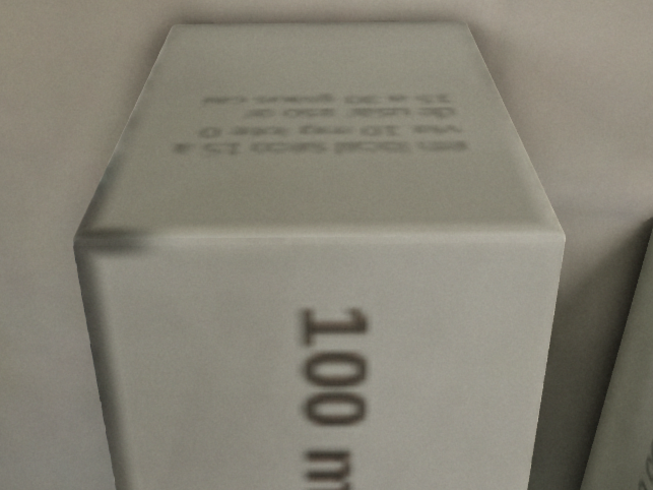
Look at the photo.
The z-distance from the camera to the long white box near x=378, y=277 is 6 centimetres.
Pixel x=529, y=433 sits 7 centimetres from the camera.
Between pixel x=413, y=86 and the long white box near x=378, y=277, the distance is 3 centimetres.
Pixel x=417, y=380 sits 7 centimetres from the camera.
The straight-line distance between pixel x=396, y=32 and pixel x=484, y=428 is 5 centimetres.
